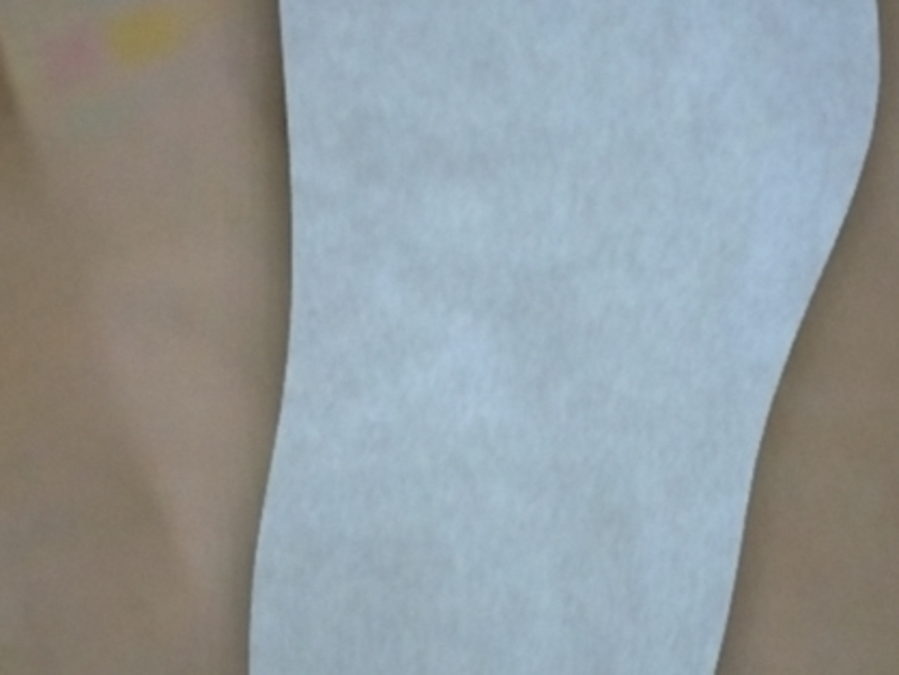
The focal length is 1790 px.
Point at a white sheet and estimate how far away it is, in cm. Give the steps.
Location: (586, 226)
Edge pixels: (292, 282), (801, 316)
Span in the image = √((801 - 292)² + (316 - 282)²) = 510 px
Actual span ≈ 5.6 cm
Distance = focal length · actual span / span in the image = 1790 · 5.6 / 510 = 19.7 cm
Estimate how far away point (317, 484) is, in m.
0.199
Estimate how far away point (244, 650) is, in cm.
20.3
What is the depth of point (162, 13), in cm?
19.8
